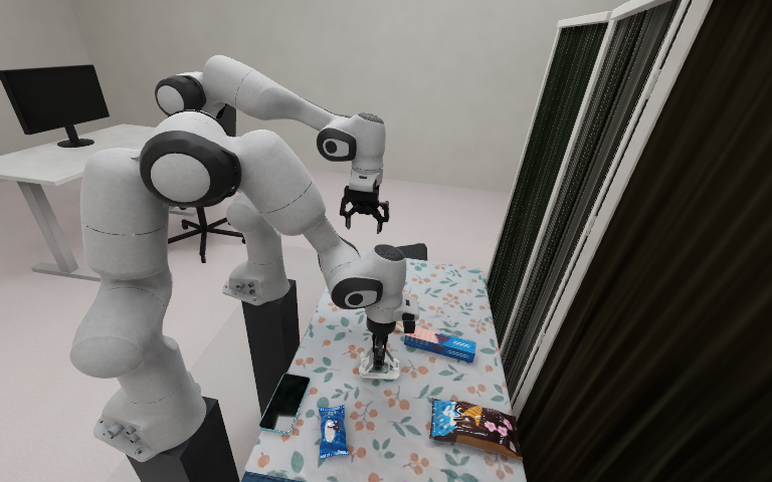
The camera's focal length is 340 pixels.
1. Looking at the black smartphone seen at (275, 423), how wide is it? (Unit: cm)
~7.7 cm
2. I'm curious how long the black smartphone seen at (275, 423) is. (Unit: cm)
~15.1 cm
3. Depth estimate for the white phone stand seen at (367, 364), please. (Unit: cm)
~92.0 cm
